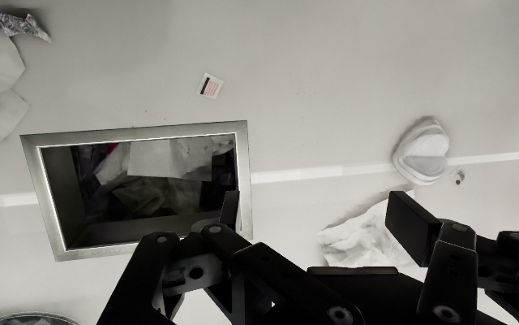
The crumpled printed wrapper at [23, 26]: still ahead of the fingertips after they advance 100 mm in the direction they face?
yes
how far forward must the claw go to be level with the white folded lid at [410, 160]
Estimated 26.0 cm.
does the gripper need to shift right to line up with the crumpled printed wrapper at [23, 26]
no
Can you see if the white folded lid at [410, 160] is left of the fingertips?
no
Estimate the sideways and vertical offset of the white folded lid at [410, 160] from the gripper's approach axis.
It's 20.4 cm to the right and 6.1 cm down in the gripper's frame.
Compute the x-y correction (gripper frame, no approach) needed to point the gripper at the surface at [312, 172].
To center the surface at [312, 172] on the tool axis, the gripper moves 5.6 cm to the right and 7.9 cm down.
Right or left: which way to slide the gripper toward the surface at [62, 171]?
For the surface at [62, 171], it's left.
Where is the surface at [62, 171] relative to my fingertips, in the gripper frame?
The TCP reaches the surface at [62, 171] after a tool-frame translation of 31.2 cm to the left, 7.3 cm down and 25.4 cm forward.
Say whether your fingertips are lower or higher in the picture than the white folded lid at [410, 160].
The fingertips are lower in the picture.
